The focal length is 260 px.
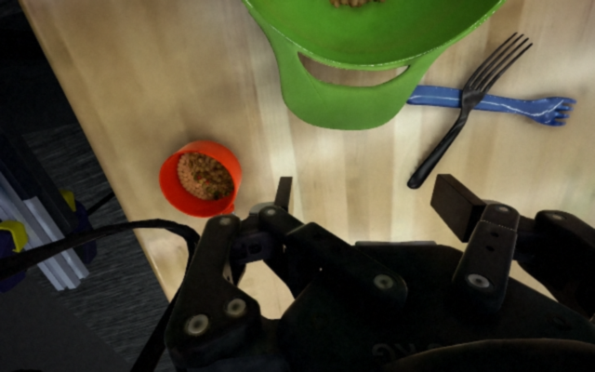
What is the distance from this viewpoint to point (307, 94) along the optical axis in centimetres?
17.2

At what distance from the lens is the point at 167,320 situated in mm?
98

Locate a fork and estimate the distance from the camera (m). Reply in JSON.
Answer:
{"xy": [420, 177], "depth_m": 0.286}

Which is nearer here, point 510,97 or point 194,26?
point 194,26

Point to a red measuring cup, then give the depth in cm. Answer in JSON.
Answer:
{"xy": [186, 198], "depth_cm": 27.9}

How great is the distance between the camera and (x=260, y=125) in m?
0.263

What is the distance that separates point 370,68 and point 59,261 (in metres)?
0.473

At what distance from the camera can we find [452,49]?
0.772ft

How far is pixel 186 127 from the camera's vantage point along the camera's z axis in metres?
0.263

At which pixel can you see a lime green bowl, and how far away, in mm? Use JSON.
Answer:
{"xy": [355, 48], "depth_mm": 199}

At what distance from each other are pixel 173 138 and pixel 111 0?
0.120 m

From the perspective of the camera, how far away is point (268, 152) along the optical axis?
0.276m

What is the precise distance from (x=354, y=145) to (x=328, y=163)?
0.033 m

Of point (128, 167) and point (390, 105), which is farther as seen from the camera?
point (128, 167)

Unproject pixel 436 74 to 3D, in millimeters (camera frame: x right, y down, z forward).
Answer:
(130, -104, 245)

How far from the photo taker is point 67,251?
384mm

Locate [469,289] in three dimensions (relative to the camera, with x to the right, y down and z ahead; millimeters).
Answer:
(45, 27, 69)

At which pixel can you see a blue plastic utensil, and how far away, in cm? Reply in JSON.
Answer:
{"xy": [548, 107], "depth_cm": 24.7}

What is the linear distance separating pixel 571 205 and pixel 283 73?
0.378 meters

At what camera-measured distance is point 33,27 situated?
0.733 feet
